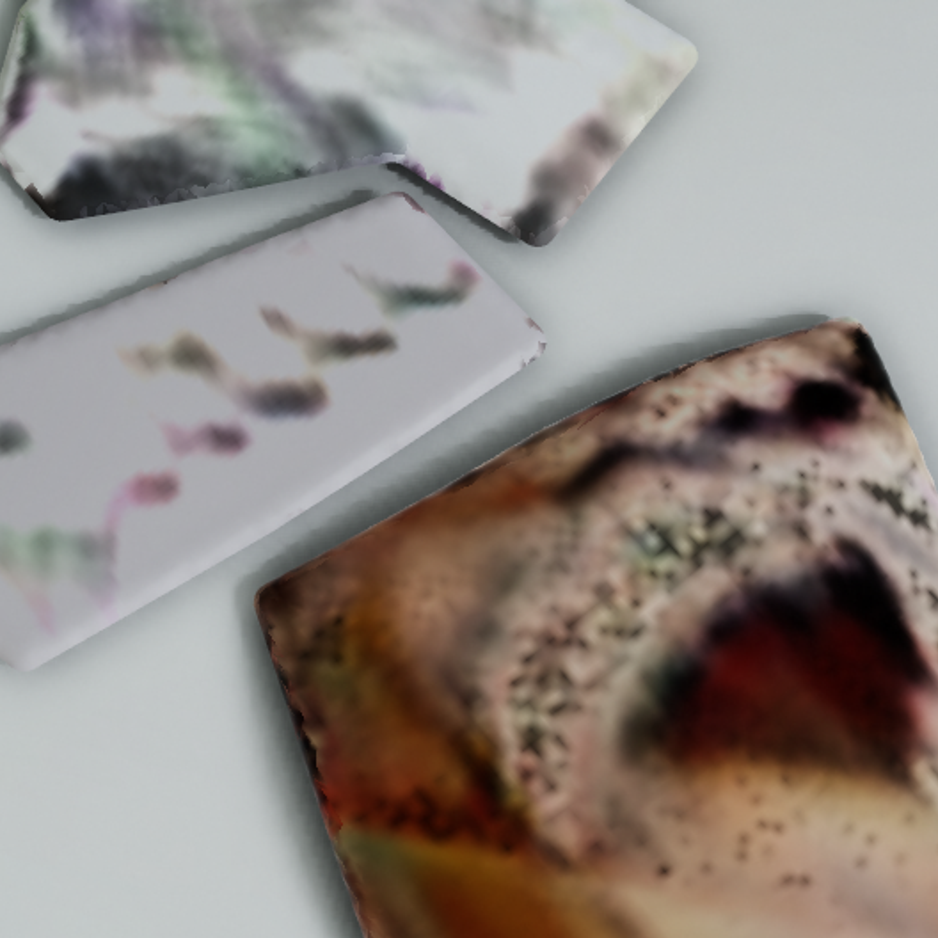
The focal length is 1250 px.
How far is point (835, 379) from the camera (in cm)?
25.3
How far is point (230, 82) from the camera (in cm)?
26.2
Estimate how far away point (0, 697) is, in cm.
24.8
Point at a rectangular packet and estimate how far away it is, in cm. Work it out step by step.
Position in the image: (379, 301)
Edges: (142, 289), (271, 532)
Size in the image = sqrt((271 - 142)^2 + (532 - 289)^2) = 275 px
Physical size: about 5.7 cm
Depth = focal length * physical size / size in the image = 1250 * 5.7 / 275 = 25.9 cm
